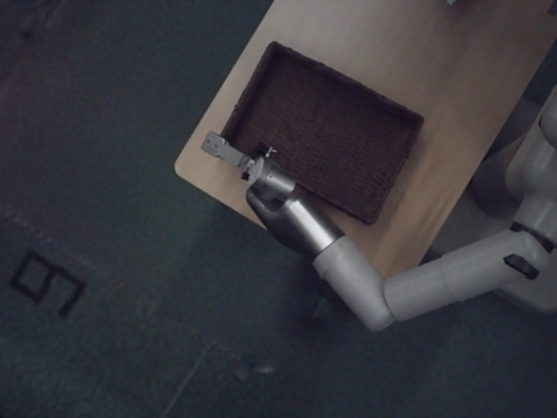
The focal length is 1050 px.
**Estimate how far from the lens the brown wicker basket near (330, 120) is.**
8 ft.

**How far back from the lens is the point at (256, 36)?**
8 ft.

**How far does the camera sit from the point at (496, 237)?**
6 ft.

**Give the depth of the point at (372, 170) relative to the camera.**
8 ft.

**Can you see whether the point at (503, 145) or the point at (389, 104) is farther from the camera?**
The point at (503, 145).

